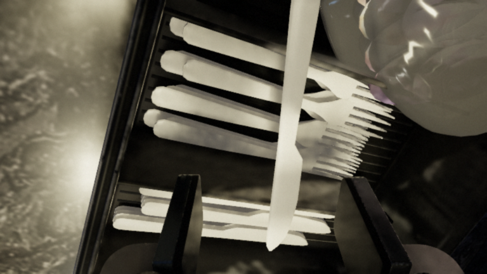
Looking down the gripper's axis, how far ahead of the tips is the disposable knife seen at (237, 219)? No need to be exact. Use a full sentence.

The approach-axis offset between the TCP and the disposable knife seen at (237, 219) is 0.11 m.

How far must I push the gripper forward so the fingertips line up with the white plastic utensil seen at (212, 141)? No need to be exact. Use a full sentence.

The approach depth from the fingertips to the white plastic utensil seen at (212, 141) is about 0.10 m.

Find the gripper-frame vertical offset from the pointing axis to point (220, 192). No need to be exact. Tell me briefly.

It's 0.05 m down in the gripper's frame.

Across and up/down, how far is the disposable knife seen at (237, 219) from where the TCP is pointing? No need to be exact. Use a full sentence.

Aiming the tool tip at the disposable knife seen at (237, 219) without moving forward requires 0.01 m left and 0.10 m down.

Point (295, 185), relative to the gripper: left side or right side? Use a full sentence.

In the photo, point (295, 185) is found to the right of the gripper.

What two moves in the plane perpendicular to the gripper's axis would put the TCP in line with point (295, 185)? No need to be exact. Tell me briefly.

The gripper should go 0.02 m right and 0.05 m down.

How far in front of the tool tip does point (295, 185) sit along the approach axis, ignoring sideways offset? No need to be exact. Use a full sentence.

The forward distance from the fingertips along the gripper's axis to point (295, 185) is 0.07 m.

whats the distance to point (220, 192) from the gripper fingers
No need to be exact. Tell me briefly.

The distance separating point (220, 192) from the fingertips is 0.09 m.

